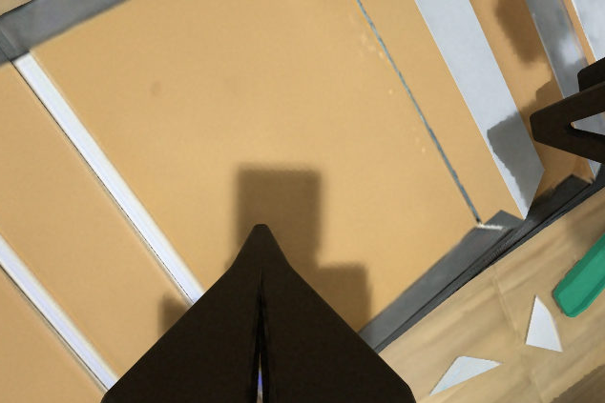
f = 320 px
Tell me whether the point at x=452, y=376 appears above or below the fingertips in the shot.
Below
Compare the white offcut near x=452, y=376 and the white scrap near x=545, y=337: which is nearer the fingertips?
The white offcut
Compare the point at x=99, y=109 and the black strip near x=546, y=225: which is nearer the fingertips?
The point at x=99, y=109
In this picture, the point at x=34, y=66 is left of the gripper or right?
Left
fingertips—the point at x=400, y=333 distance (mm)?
119 mm
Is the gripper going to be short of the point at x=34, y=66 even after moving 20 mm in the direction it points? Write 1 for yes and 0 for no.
1
